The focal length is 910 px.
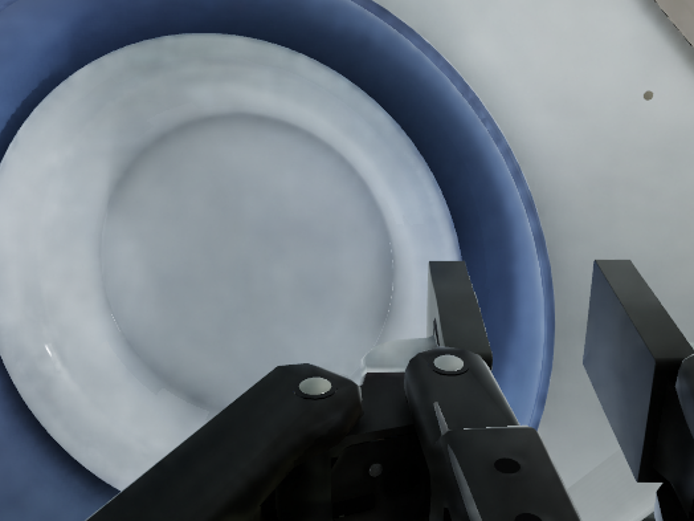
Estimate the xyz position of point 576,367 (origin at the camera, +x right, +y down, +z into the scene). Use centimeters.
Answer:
(6.8, 3.2, 26.9)

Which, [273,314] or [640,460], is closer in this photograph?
[640,460]

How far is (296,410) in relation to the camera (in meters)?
0.115

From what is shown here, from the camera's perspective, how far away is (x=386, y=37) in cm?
22.5

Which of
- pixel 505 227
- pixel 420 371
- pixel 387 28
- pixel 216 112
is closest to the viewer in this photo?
pixel 420 371

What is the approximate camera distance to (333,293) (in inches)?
10.66

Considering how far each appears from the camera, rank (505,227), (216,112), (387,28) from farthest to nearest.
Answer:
(216,112) → (505,227) → (387,28)

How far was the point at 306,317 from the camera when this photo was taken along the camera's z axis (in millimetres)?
274

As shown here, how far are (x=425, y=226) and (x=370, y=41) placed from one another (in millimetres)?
50

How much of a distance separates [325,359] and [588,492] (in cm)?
9.0

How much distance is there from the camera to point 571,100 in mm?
251

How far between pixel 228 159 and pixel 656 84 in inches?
4.78

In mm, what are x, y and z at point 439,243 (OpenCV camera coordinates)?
(23, -4, 232)

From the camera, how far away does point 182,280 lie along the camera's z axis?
0.279 m

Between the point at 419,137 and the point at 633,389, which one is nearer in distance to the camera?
the point at 633,389

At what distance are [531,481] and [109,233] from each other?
209 mm

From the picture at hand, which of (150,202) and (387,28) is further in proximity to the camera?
(150,202)

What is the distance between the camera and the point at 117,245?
0.280 metres

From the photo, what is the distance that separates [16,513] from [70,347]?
0.162 feet

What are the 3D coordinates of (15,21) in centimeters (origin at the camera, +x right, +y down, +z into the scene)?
(-7.9, -5.7, 21.8)

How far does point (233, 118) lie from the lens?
26.4 centimetres

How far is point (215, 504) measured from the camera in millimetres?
98

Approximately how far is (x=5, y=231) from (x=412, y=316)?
116 mm
